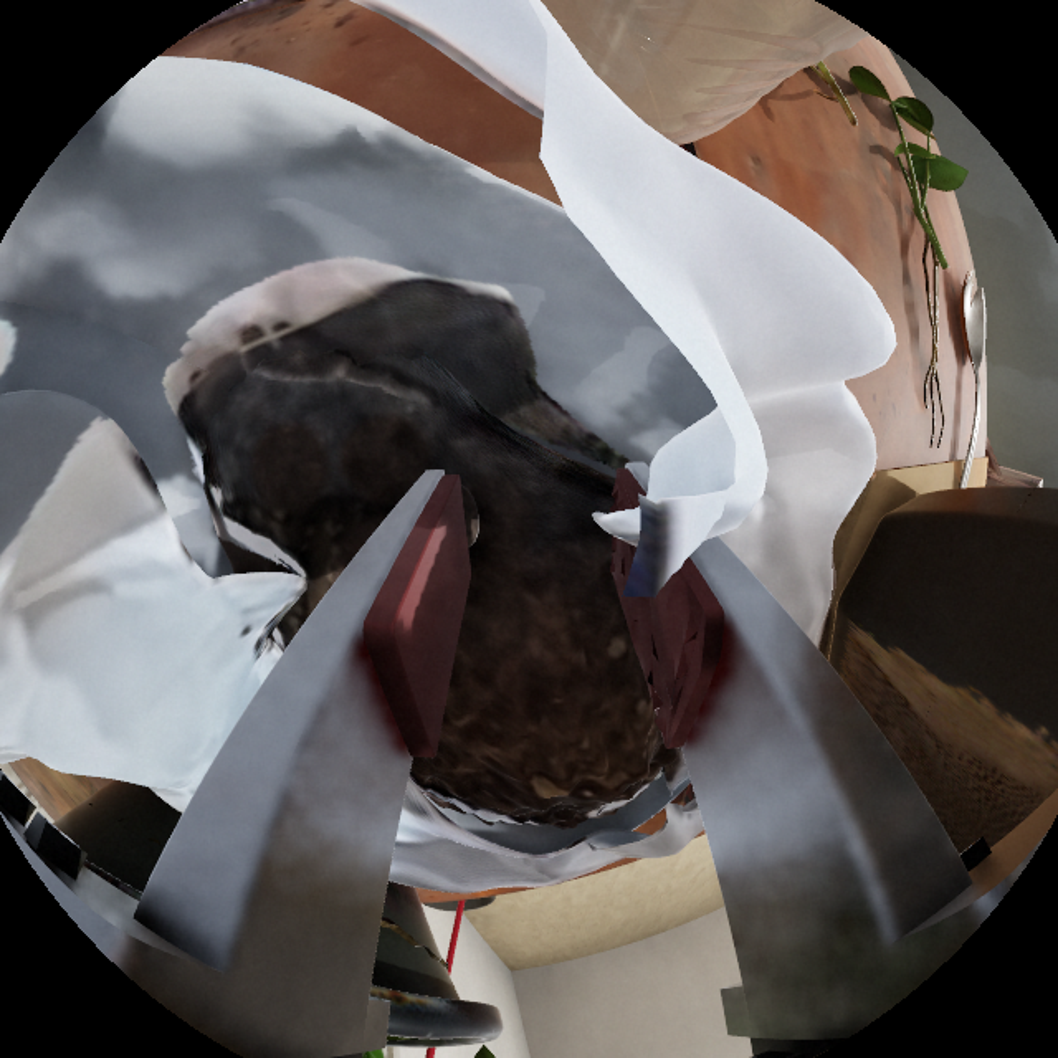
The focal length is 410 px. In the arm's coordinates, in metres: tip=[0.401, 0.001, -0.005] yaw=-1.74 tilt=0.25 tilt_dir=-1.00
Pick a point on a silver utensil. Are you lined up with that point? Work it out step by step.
Silver utensil: at (962, 485)
Spot straight below the gripper: (514, 494)
Offset right in the image ≈ 0.285 m
Offset up in the image ≈ -0.007 m, ignoring height (the point only appears above the landing spot because of the viewpoint)
Image right, in the arm's axes = (cos(yaw), sin(yaw)) = (cos(-1.74), sin(-1.74)) = (-0.168, -0.986)
Image up, in the arm's axes = (-sin(yaw), cos(yaw)) = (0.986, -0.168)
Move = offset right · image right + offset up · image up = 0.285 · (-0.168, -0.986) + (-0.007) · (0.986, -0.168) = (-0.055, -0.280) m
Target = tip + move = (0.401, 0.001) + (-0.055, -0.280) = (0.346, -0.279) m
Distance to move = √((-0.055)² + (-0.280)²) = 0.285 m
Lined up (within 0.02 m)? 0.285 ≥ 0.02, so no
